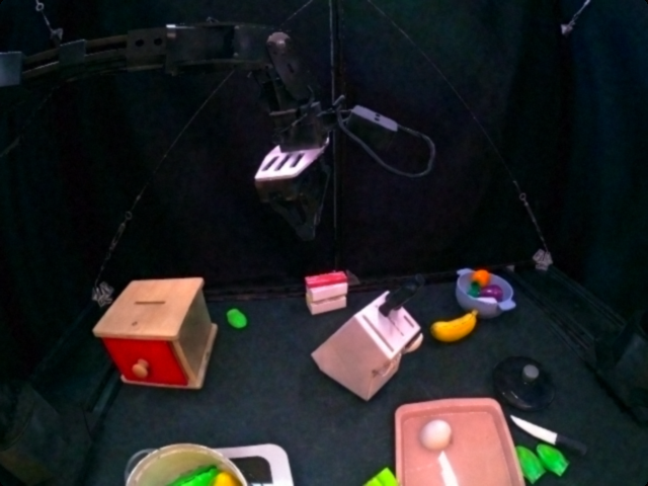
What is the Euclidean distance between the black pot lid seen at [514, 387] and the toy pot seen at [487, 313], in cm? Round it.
17 centimeters

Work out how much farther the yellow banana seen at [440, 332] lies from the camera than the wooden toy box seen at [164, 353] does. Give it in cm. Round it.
10 centimeters

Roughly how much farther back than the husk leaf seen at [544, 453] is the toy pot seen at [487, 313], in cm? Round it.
25 centimeters

